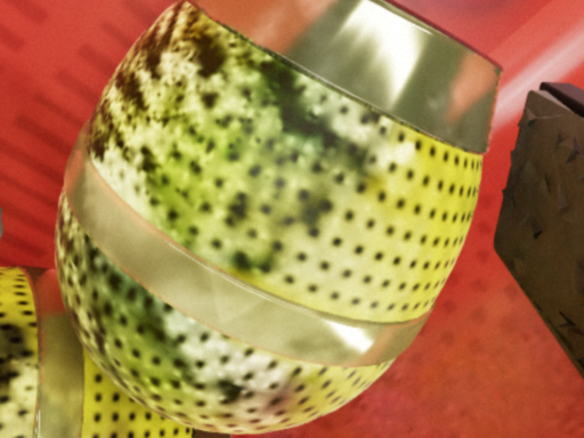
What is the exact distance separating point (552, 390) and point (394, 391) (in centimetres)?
2.8

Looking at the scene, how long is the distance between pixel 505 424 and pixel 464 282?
0.084 feet

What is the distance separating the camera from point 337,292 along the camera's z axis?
6.0cm

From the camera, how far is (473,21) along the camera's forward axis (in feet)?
0.343

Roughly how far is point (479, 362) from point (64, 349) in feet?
0.221

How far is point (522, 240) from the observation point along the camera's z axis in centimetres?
7.7

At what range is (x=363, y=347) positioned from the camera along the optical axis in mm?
66

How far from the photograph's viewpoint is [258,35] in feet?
0.187

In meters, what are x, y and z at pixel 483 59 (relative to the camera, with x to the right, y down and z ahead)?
(0.021, -0.017, 0.062)

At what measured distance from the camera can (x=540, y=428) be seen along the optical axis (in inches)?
3.62

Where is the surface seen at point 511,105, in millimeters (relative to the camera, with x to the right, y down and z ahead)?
(44, -23, 115)

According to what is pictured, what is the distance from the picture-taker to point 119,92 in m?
0.065

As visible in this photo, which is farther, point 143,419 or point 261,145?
point 143,419

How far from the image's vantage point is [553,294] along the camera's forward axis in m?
0.069

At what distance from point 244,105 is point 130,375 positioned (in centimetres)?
3.5

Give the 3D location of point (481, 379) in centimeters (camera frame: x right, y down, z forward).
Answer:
(3.2, 2.7, 9.9)

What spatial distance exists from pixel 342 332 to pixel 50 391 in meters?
0.044

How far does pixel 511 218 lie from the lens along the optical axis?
0.265 ft

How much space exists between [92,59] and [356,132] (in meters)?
0.054

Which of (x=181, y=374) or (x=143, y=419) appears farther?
(x=143, y=419)

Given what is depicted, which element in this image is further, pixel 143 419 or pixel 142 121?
pixel 143 419
